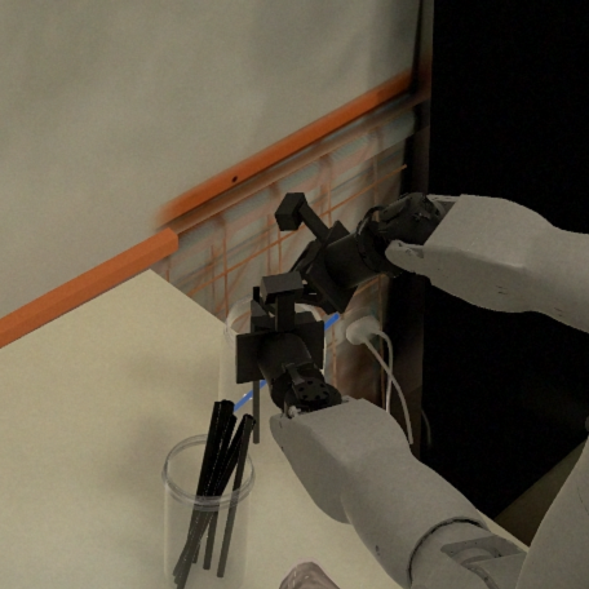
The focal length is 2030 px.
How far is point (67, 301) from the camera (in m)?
2.66
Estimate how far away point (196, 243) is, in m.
2.80
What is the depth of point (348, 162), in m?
2.96
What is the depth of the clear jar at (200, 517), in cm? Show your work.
Physical size: about 9.5 cm
Opposite edges: (164, 517), (250, 517)
Size in pixels = 250 - 164 = 86 px
Depth = focal length * physical size / size in pixels = 2030 * 9.5 / 86 = 224.2 cm
